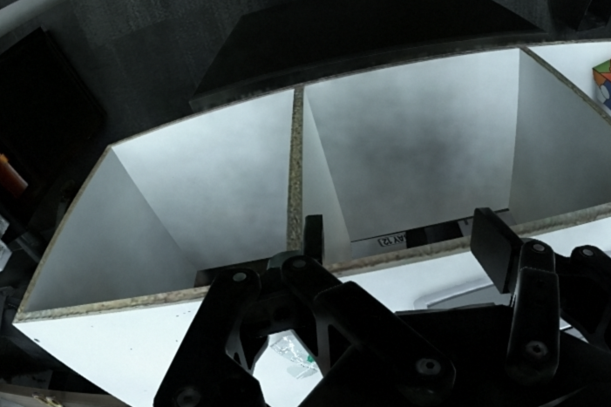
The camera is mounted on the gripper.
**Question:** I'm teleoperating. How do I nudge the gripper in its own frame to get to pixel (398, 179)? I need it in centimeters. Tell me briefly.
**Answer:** It's 8.2 cm right, 11.0 cm down and 38.4 cm forward.

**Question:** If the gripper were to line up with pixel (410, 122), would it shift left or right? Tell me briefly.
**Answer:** Looks like right.

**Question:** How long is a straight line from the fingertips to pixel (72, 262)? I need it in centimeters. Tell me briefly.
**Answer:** Roughly 39.7 cm.

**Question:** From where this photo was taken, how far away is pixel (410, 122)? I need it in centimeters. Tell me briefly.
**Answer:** Looks like 49.9 cm.

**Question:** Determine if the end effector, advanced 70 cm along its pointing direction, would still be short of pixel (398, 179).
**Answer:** Nope.

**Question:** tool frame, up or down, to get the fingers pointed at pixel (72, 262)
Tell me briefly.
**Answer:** Shift down.

